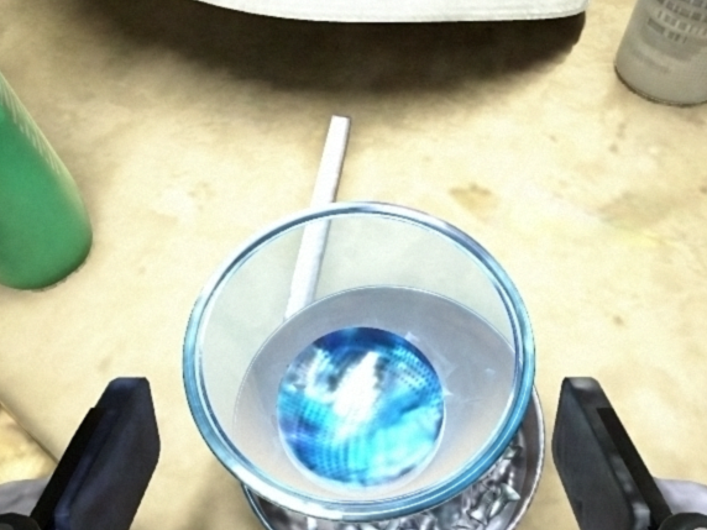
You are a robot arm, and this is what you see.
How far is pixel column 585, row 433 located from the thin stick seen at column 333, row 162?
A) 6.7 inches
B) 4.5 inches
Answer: A
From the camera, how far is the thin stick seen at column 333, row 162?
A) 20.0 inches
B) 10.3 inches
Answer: B
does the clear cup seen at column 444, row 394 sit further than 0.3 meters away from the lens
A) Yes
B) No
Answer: B
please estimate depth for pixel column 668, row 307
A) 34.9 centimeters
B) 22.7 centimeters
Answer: B
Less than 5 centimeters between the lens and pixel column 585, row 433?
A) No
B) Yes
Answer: A
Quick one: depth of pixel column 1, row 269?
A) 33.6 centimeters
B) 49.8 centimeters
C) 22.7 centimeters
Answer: C
